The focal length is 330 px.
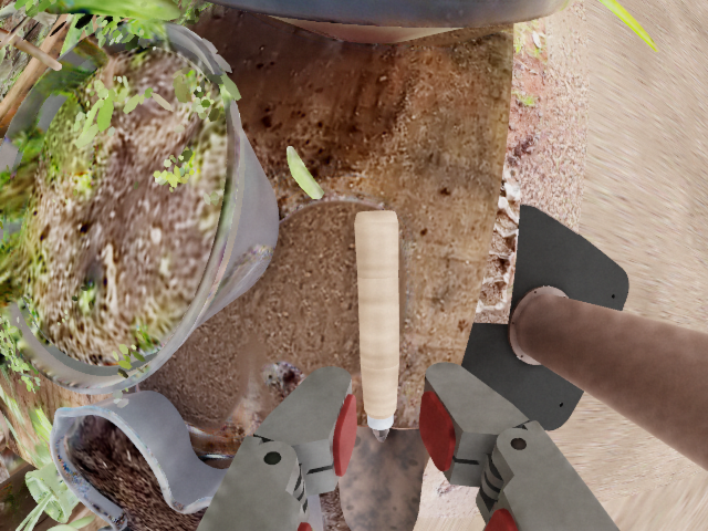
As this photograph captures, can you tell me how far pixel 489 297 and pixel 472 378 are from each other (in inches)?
15.03

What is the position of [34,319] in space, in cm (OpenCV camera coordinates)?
(-13.2, 2.2, 9.2)

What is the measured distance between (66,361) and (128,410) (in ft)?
0.29

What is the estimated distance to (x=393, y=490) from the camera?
19.6 centimetres

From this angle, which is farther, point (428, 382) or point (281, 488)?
point (428, 382)

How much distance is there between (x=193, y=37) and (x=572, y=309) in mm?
666

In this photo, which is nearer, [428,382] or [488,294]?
[428,382]

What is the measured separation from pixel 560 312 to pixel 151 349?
65.9cm

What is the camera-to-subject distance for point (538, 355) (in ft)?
1.97

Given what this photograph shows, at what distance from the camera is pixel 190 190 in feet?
0.29

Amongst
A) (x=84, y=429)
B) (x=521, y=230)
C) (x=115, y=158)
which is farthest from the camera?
(x=521, y=230)

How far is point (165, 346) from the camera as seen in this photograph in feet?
0.26

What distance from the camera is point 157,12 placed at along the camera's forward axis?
78mm

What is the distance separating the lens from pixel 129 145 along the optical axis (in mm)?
105

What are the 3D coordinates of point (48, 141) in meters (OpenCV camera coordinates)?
(-0.138, -0.056, 0.098)

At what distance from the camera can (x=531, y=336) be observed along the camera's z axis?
2.028ft

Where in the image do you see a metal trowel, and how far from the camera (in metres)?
[375,475], 0.199 metres

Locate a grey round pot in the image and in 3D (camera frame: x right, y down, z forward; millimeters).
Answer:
[117, 242], at (-82, -8, 96)

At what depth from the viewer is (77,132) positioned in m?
0.10
